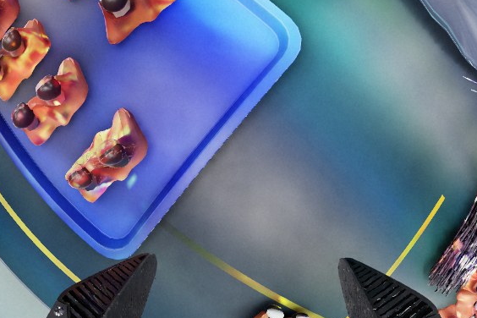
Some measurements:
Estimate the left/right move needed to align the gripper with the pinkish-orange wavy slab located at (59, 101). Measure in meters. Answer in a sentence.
Measured left/right from the fingertips, the pinkish-orange wavy slab located at (59, 101) sits 0.141 m left.

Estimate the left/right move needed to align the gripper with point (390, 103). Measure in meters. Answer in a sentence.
Measured left/right from the fingertips, point (390, 103) sits 0.131 m right.

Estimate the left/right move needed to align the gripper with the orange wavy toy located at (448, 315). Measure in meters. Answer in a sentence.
Measured left/right from the fingertips, the orange wavy toy located at (448, 315) sits 0.293 m right.

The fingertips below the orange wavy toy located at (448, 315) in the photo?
No.

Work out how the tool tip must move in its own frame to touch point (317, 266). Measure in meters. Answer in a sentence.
In the end effector's own frame, reaching point (317, 266) takes a move of 0.061 m right, 0.093 m down and 0.062 m forward.

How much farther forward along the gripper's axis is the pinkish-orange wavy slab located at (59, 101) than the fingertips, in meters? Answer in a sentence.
In the gripper's forward direction, the gap from the tips to the pinkish-orange wavy slab located at (59, 101) measures 0.040 m.

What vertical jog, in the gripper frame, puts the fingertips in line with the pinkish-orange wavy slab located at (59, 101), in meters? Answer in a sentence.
On the wrist cam picture, the pinkish-orange wavy slab located at (59, 101) is away from where the fingers aim, vertically, by 0.074 m up.

